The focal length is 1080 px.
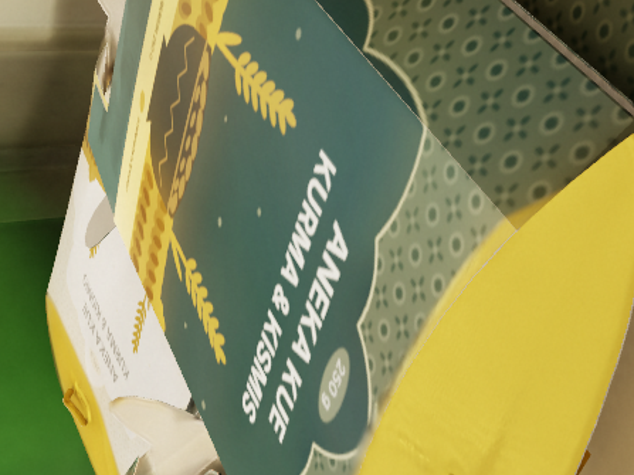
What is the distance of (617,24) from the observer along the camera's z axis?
0.559 ft

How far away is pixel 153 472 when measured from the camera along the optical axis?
0.345 meters

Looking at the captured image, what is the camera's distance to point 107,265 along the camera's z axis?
0.522 metres

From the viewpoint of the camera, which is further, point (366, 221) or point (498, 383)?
point (366, 221)

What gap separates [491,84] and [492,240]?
0.087ft

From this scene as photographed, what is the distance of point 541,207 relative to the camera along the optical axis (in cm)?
15.1

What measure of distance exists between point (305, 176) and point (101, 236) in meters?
0.166

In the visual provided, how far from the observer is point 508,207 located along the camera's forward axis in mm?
155

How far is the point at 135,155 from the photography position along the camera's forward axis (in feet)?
0.972

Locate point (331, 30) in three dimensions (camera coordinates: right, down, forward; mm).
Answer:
(3, -38, 199)

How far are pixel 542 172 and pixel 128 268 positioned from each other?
0.366 meters

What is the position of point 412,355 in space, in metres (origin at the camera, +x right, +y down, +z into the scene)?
(0.016, 0.019, 0.175)

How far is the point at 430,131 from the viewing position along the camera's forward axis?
0.561 ft

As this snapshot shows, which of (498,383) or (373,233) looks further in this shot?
(373,233)

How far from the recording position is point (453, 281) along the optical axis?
0.165m

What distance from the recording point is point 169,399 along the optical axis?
0.481 metres

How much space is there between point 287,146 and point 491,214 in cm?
6.7

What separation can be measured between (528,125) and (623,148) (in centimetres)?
2.5

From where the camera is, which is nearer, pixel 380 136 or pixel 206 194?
pixel 380 136

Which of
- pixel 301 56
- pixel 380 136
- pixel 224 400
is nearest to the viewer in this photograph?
pixel 380 136

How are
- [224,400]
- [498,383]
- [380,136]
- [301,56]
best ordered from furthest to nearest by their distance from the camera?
[224,400] → [301,56] → [380,136] → [498,383]

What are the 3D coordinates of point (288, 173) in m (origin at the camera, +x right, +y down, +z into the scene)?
(-0.006, -0.013, 0.213)

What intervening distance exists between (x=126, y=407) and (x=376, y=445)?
174 millimetres
